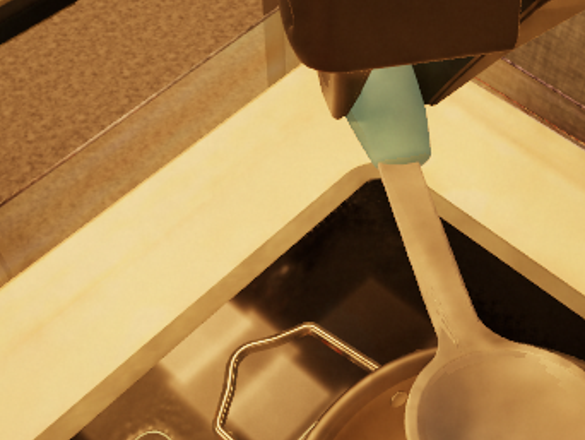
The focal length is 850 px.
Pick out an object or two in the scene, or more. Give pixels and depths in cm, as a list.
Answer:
- spoon (495,439): 15.8 cm

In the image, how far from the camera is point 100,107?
1162 millimetres

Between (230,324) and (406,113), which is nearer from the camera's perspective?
(406,113)

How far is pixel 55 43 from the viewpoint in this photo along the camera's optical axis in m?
1.236

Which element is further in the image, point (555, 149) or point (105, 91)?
point (105, 91)

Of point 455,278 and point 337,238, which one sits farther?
point 337,238

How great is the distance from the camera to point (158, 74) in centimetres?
119.5

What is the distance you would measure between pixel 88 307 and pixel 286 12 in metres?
0.181

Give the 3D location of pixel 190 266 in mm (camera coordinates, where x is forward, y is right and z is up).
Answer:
(255, -30, -14)

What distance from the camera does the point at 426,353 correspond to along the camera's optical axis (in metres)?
0.198

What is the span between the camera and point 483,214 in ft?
0.861

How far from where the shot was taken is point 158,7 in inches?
50.23

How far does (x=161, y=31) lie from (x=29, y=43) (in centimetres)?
18.7

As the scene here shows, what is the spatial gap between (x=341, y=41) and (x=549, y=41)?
1.038ft

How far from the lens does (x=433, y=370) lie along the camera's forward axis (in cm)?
15.8

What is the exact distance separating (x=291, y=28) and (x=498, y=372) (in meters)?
0.106

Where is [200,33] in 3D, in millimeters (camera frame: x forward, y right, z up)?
(1242, -133, 271)

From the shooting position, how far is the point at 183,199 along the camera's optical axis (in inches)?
10.58
